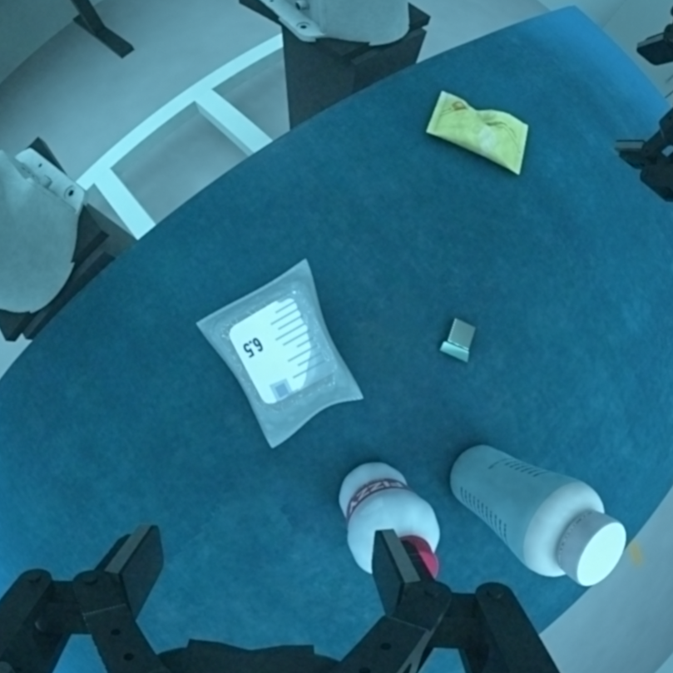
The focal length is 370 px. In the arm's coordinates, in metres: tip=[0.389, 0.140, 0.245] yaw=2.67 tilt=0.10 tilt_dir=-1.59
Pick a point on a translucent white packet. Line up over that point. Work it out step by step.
Translucent white packet: pixel (299, 381)
Going straight down, the gripper lands at: (288, 444)
Gap right in the picture: about 0.011 m
Gap up in the picture: about 0.060 m
Picture right, in the arm's axes = (cos(yaw), sin(yaw)) = (cos(2.67), sin(2.67)) = (-0.891, 0.454)
Picture up, in the arm's axes = (-sin(yaw), cos(yaw)) = (-0.454, -0.891)
Move = gap right * picture right + gap up * picture up = 0.011 * (-0.891, 0.454) + 0.060 * (-0.454, -0.891) = (-0.037, -0.048) m
Target = tip + move = (0.389, 0.140) + (-0.037, -0.048) = (0.352, 0.092) m
Distance to move = sqrt((-0.037)^2 + (-0.048)^2) = 0.061 m
Lined up to begin with (within 0.02 m)? 0.061 >= 0.02, so no
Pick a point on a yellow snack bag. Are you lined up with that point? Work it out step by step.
Yellow snack bag: pixel (456, 125)
Going straight down, the gripper lands at: (288, 444)
Gap right in the picture: about 0.178 m
Gap up in the picture: about 0.321 m
Picture right, in the arm's axes = (cos(yaw), sin(yaw)) = (cos(2.67), sin(2.67)) = (-0.891, 0.454)
Picture up, in the arm's axes = (-sin(yaw), cos(yaw)) = (-0.454, -0.891)
Move = gap right * picture right + gap up * picture up = 0.178 * (-0.891, 0.454) + 0.321 * (-0.454, -0.891) = (-0.304, -0.205) m
Target = tip + move = (0.389, 0.140) + (-0.304, -0.205) = (0.085, -0.065) m
Distance to move = sqrt((-0.304)^2 + (-0.205)^2) = 0.367 m
Lined up (within 0.02 m)? 0.367 >= 0.02, so no
